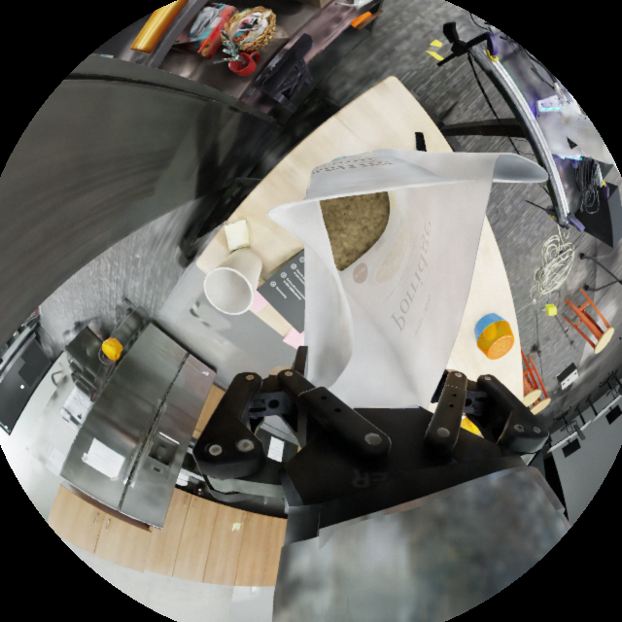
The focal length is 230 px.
Roughly how far is the cup at pixel (232, 287) from the orange bowl at pixel (489, 342) in the actual scene?
25.7 in.
Which object, the cup at pixel (232, 287) or the spot at pixel (505, 244), has more distance to the camera?
The spot at pixel (505, 244).
how much further back is the spot at pixel (298, 79) compared to the orange bowl at pixel (489, 342)
2.9 in.
Which is closest to the camera between the spot at pixel (465, 297) and the yellow sticky notes at pixel (235, 234)?
The spot at pixel (465, 297).
How far off is the spot at pixel (293, 213) from whoever took this picture?
3.6 in.
Say the depth of the spot at pixel (397, 419).
3.2 in.
If I'm looking through this camera, how far away is the spot at pixel (366, 124)?
12.3 in.
